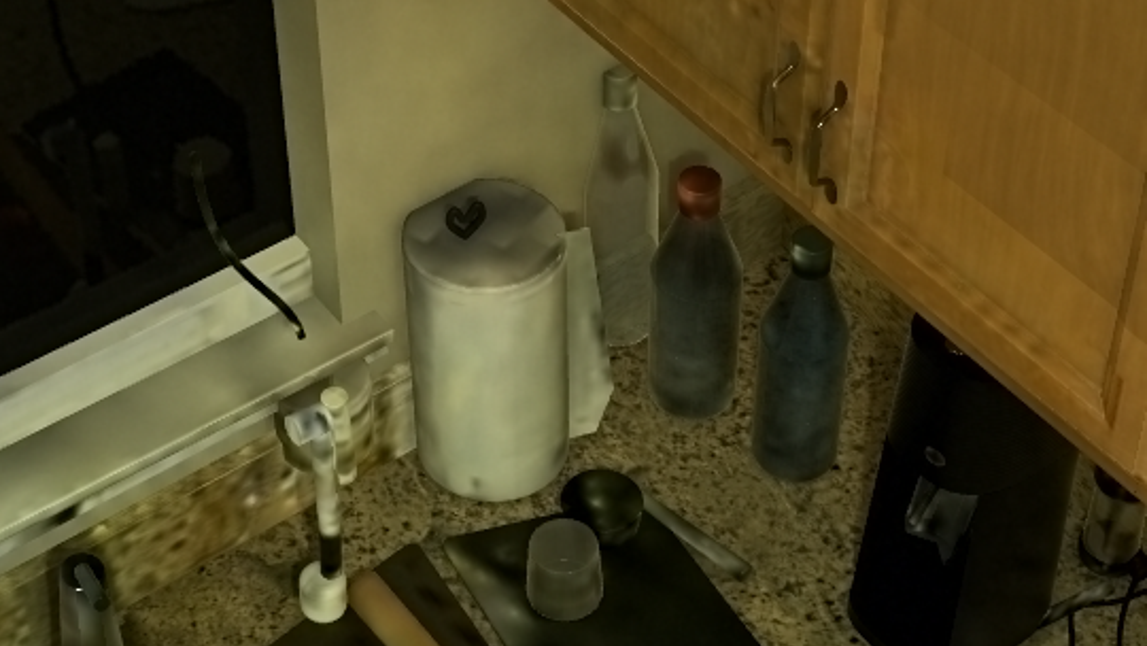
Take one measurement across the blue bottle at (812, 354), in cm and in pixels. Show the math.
Physical size ≈ 8.1 cm
Opposite edges: (758, 350), (847, 357)
Size in pixels = √((847 − 758)² + (357 − 350)²) = 89 px
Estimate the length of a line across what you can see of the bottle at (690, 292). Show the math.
Physical size ≈ 8.7 cm
Opposite edges: (650, 290), (741, 295)
Size in pixels = √((741 − 650)² + (295 − 290)²) = 91 px
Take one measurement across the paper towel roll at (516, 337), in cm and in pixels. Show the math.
Physical size ≈ 18.9 cm
Opposite edges: (409, 346), (605, 331)
Size in pixels = √((605 − 409)² + (346 − 331)²) = 197 px
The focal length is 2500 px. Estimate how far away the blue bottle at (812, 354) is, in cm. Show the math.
Depth = focal length × physical size ÷ size in pixels = 2500 × 8.1 ÷ 89 = 227.5 cm
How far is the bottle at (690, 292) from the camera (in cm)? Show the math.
Depth = focal length × physical size ÷ size in pixels = 2500 × 8.7 ÷ 91 = 239.0 cm
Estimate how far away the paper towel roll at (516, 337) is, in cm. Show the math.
Depth = focal length × physical size ÷ size in pixels = 2500 × 18.9 ÷ 197 = 239.8 cm
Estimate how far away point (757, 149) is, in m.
2.020
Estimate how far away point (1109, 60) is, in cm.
161.6
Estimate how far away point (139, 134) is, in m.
2.175
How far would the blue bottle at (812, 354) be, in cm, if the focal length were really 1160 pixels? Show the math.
Depth = focal length × physical size ÷ size in pixels = 1160 × 8.1 ÷ 89 = 105.6 cm
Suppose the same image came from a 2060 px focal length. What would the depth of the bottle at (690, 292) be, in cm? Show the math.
Depth = focal length × physical size ÷ size in pixels = 2060 × 8.7 ÷ 91 = 196.9 cm
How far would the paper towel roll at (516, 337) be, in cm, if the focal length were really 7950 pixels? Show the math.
Depth = focal length × physical size ÷ size in pixels = 7950 × 18.9 ÷ 197 = 762.7 cm
